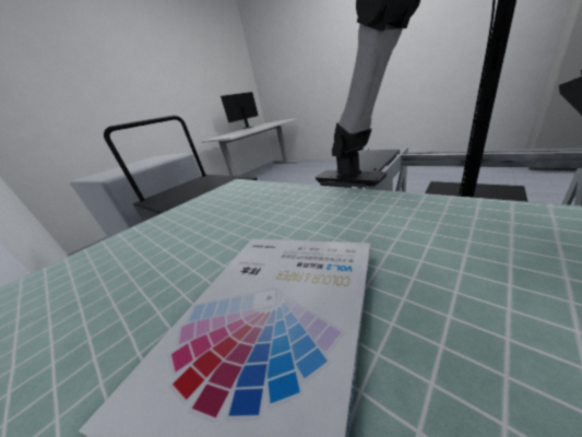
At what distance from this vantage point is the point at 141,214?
3.684ft

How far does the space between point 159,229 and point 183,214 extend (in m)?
0.085

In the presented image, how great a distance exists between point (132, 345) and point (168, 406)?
13.2cm

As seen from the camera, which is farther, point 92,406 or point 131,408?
point 92,406

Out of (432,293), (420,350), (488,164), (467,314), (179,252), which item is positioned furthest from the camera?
(488,164)

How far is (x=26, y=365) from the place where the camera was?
296 mm

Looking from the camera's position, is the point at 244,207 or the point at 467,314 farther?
the point at 244,207

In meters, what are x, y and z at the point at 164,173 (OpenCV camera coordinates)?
(-0.775, -0.276, 1.369)

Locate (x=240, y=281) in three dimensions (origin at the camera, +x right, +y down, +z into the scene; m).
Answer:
(-0.072, 0.093, 0.321)

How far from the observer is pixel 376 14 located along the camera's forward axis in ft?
1.143

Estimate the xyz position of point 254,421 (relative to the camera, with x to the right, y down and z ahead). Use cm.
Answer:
(-2.8, 16.1, 17.3)

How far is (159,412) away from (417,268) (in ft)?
1.067

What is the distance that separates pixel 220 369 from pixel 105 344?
19.6 cm

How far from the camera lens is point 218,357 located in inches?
8.88

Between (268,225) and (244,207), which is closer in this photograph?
(268,225)

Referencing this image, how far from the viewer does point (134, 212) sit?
4.111ft

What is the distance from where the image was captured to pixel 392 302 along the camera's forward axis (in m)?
0.261

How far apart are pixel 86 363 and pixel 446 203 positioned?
621 millimetres

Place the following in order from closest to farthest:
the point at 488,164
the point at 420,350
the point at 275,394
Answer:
the point at 275,394
the point at 420,350
the point at 488,164

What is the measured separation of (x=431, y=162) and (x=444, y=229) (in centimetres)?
45.7

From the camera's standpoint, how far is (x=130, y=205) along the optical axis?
4.044 ft

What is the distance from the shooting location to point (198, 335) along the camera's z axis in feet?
0.834

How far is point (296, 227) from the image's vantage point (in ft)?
1.523
